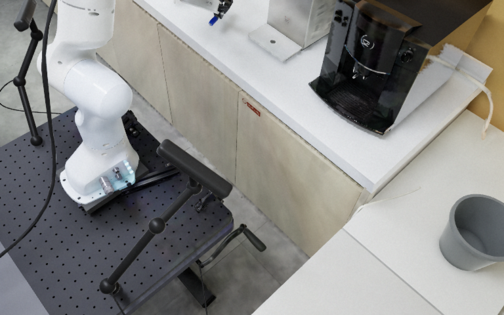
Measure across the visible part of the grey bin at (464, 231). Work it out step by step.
True size: about 20.8 cm
Edges: (471, 194), (471, 271)
Size in pixels = 271 - 194 = 77 px
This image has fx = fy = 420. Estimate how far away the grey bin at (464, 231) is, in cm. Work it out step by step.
Distance = focal length * true size / size in pixels = 420 * 20.8 / 77 = 113.5 cm
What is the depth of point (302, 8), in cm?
135.9
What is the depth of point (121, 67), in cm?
227.5
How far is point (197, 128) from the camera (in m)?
1.93
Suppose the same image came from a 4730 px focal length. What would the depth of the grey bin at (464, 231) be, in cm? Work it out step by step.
Distance = focal length * true size / size in pixels = 4730 * 20.8 / 77 = 1277.7 cm
